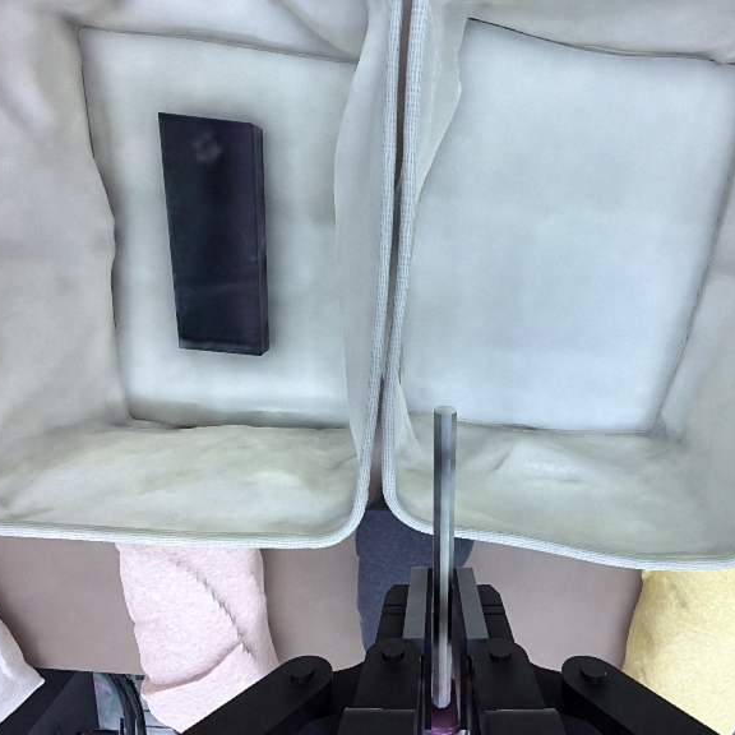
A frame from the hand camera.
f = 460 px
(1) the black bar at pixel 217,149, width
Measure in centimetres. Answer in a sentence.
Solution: To grasp the black bar at pixel 217,149, the gripper must open about 6.2 centimeters.
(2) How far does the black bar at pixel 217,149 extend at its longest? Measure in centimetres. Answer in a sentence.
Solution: Judging from the image, the black bar at pixel 217,149 is about 15.1 centimeters long.
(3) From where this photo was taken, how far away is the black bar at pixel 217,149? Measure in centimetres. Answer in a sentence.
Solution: The range from the camera to the black bar at pixel 217,149 is 29.4 centimeters.
